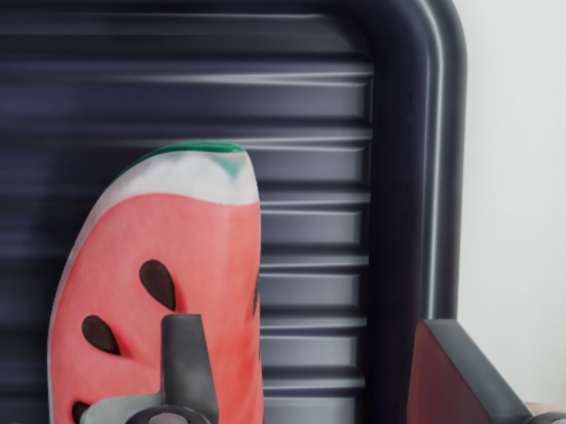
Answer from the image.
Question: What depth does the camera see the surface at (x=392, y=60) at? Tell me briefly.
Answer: Roughly 0.258 metres from the viewpoint.

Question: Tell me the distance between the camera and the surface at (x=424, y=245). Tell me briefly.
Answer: About 0.247 metres from the camera.

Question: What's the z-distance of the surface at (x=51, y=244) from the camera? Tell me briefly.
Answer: Close to 0.261 metres.

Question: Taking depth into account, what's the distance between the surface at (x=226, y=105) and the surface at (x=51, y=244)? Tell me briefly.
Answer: About 0.061 metres, straight-line.

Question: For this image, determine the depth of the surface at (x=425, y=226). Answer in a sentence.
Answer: The camera is 0.246 metres from the surface at (x=425, y=226).

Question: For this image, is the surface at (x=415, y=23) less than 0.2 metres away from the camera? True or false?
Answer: false

